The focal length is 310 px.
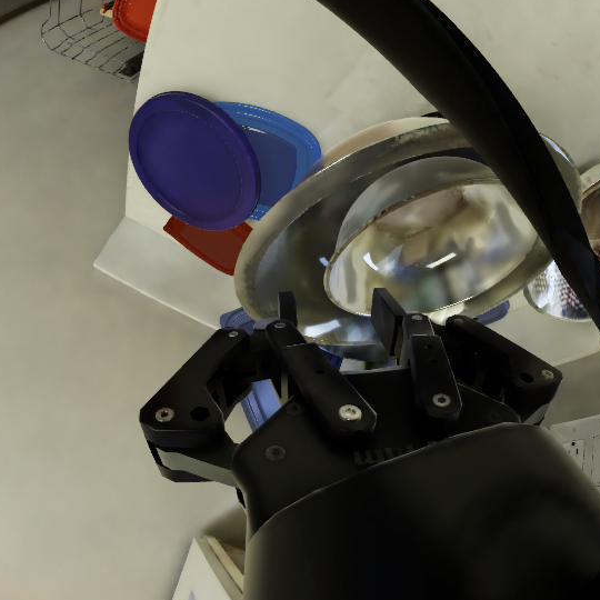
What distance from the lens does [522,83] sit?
0.16 m

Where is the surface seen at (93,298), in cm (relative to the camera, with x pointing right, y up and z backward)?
(-33.5, -0.6, -42.7)

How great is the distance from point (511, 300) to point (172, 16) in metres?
0.58

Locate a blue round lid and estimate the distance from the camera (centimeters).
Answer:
(168, 147), 29.7 centimeters

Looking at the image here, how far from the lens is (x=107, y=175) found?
1.602 ft

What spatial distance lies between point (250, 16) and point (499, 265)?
1.059 ft

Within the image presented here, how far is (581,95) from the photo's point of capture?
14.4cm

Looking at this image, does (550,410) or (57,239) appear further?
(57,239)

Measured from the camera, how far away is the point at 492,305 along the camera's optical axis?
285 mm

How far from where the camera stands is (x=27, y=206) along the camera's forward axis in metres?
0.39

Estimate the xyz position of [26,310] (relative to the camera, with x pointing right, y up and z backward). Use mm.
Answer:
(-435, -34, -357)

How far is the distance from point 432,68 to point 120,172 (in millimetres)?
655

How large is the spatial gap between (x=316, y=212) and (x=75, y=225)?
0.45 metres

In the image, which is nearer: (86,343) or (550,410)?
(550,410)

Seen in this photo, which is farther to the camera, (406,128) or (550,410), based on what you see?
(550,410)

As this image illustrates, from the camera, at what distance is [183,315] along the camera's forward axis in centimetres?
50.0

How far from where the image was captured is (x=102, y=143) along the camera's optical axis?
1.629ft

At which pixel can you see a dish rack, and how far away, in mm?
(133, 68), 428 mm

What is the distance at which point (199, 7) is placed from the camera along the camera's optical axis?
16.5cm
